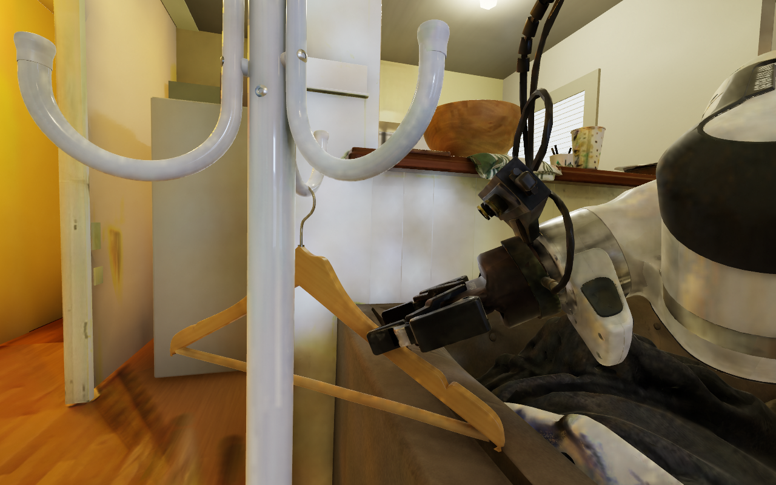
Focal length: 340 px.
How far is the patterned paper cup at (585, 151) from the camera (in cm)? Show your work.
True span ≈ 11.2 cm
Edge pixels: (584, 168), (588, 126)
Apparent span = √((588 - 584)² + (168 - 126)²) = 42 px
Depth = focal length × true span / apparent span = 340 × 11.2 / 42 = 90.7 cm
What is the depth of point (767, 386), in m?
0.91
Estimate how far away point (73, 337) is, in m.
1.60
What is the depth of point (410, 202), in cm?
86.9
